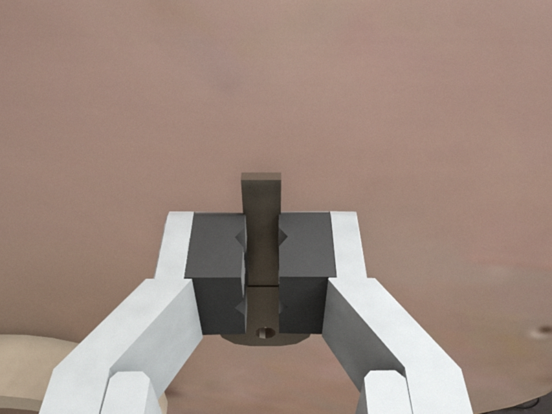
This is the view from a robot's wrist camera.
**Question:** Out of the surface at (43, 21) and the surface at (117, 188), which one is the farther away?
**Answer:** surface at (117, 188)

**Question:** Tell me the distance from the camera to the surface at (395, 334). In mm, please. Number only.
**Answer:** 77

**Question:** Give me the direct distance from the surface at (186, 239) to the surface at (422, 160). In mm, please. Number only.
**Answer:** 61

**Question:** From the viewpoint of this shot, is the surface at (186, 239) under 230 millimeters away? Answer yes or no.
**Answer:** Yes.

